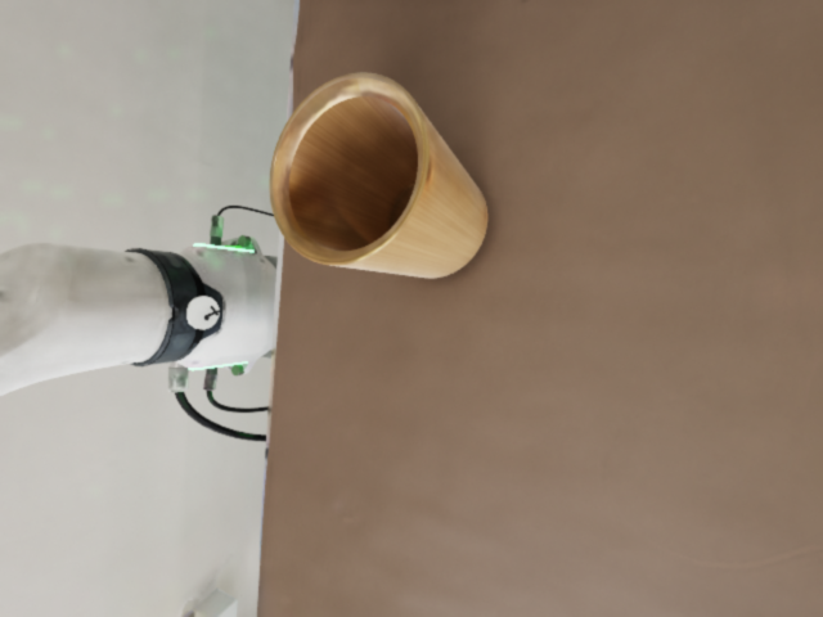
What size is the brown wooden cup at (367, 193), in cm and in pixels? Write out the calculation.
True size ≈ 11.4 cm
Opposite edges: (301, 103), (428, 277)
Size in the image = √((428 − 301)² + (277 − 103)²) = 215 px
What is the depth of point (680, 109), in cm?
21.3
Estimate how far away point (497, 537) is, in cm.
26.3
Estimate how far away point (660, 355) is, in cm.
22.1
